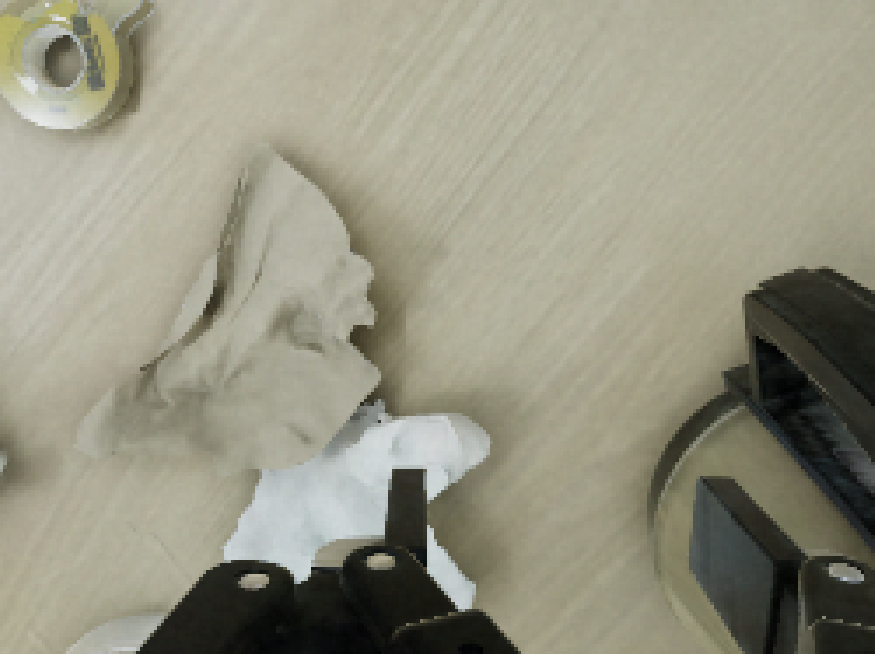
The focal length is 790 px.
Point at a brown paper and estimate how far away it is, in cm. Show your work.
Pixel: (232, 393)
Edge pixels: (185, 304), (353, 409)
Size in the image = sqrt((353 - 185)**2 + (409 - 304)**2) = 198 px
Actual size ~ 8.8 cm
Depth = focal length * actual size / size in the image = 790 * 8.8 / 198 = 35.1 cm
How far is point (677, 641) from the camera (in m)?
0.388
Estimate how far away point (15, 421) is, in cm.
38.2
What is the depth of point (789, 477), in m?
0.281
